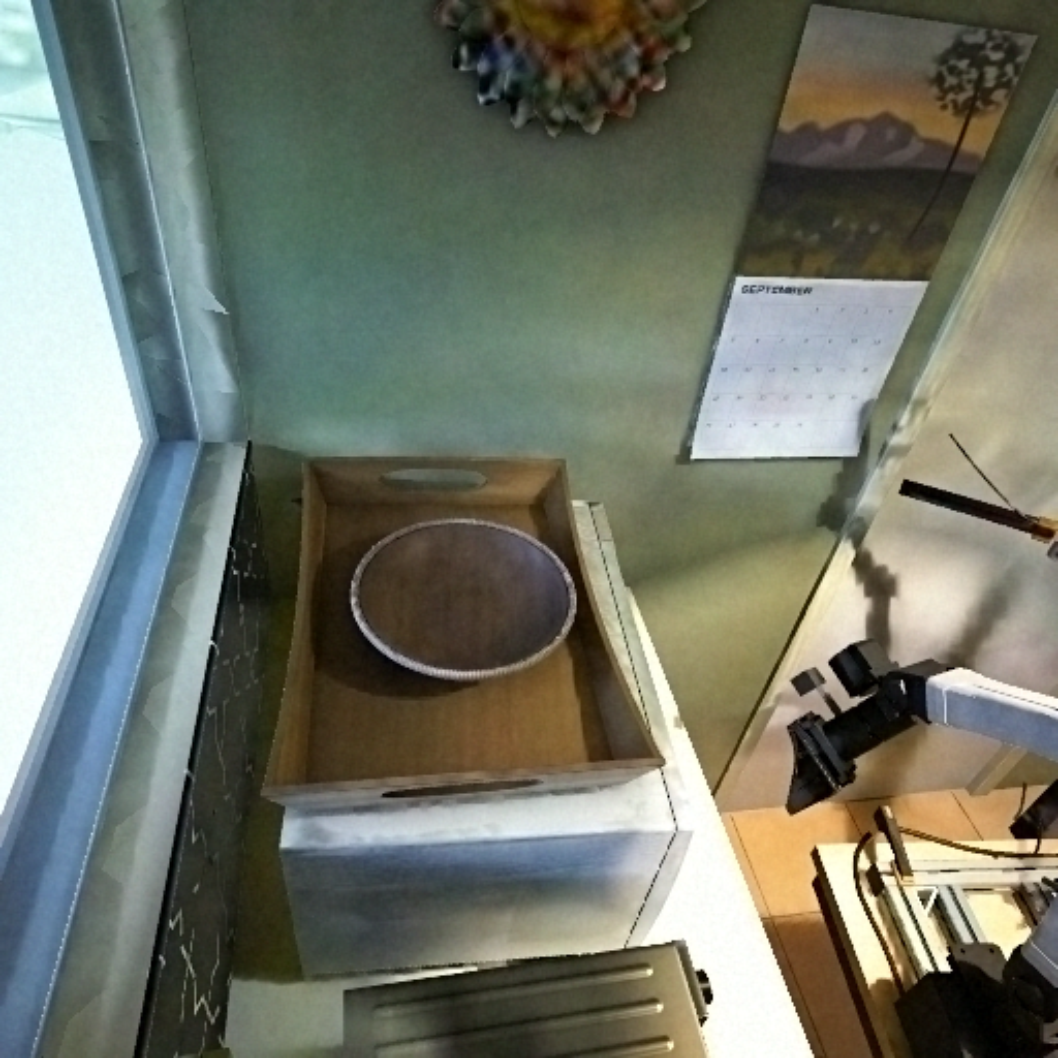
Prompt: Could you tell me the width of the brown bowl?
Response: 9.9 inches

Prompt: The brown bowl is how far from the camera?
Response: 34.3 inches

Prompt: the depth at the wall calendar?
Response: 43.9 inches

Prompt: How far would I have to move to get from the brown bowl at column 449, row 629 to the wall calendar at column 796, row 327 in a straight line?
Response: 26.8 inches

